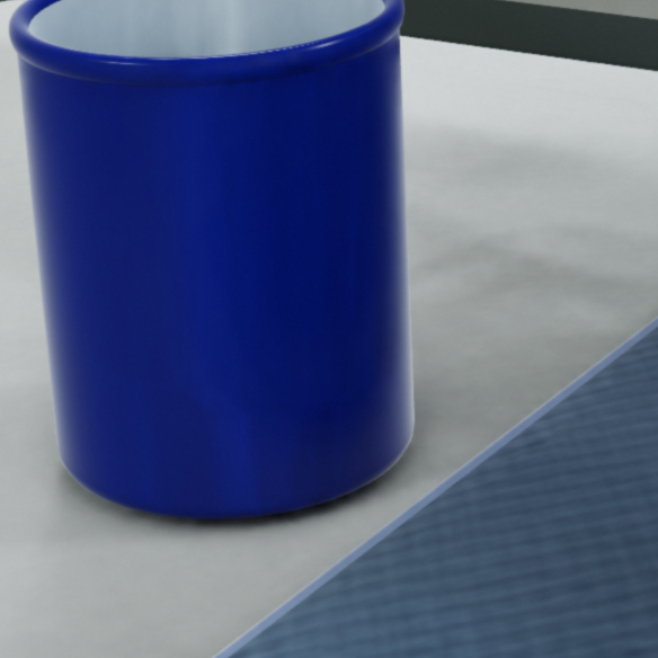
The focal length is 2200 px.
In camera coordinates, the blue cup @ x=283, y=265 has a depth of 39.3 centimetres.
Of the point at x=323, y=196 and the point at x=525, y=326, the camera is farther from the point at x=525, y=326.
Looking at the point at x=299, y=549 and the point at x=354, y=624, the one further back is the point at x=299, y=549.
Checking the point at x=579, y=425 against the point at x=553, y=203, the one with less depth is the point at x=579, y=425.
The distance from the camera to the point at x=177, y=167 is 38.3 centimetres.
